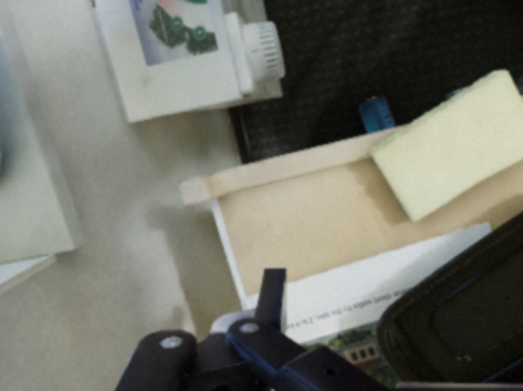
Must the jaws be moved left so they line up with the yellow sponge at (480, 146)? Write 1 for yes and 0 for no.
0

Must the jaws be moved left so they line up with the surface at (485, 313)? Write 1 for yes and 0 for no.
0

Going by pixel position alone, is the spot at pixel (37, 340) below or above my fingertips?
below

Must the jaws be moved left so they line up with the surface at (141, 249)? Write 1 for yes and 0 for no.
1

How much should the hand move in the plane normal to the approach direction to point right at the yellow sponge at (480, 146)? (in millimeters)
right 95; up 27

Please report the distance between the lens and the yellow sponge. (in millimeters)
332

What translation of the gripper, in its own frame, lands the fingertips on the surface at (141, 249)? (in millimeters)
left 211; down 92; forward 263

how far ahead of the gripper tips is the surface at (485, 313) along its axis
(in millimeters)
191

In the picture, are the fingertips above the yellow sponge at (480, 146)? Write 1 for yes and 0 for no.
0

